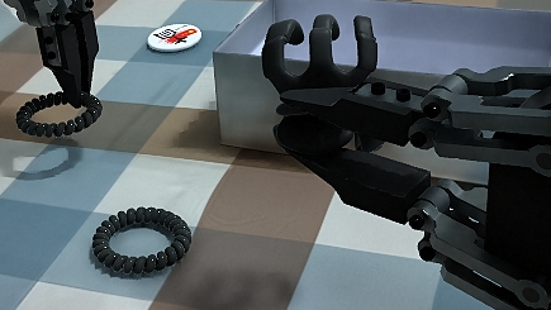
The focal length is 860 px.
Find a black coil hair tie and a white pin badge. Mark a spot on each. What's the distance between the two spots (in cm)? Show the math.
Black coil hair tie: pixel (58, 132), depth ~ 51.8 cm
White pin badge: pixel (171, 43), depth ~ 68.1 cm
Gap in the image plane ~ 10.0 cm
Depth gap = 68.1 - 51.8 = 16.3 cm
Total distance = sqrt(gap in the image plane**2 + depth gap**2) = sqrt(10.0**2 + 16.3**2) = 19.1 cm
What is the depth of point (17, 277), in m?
0.455
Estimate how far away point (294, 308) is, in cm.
40.9
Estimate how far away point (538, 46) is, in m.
0.519
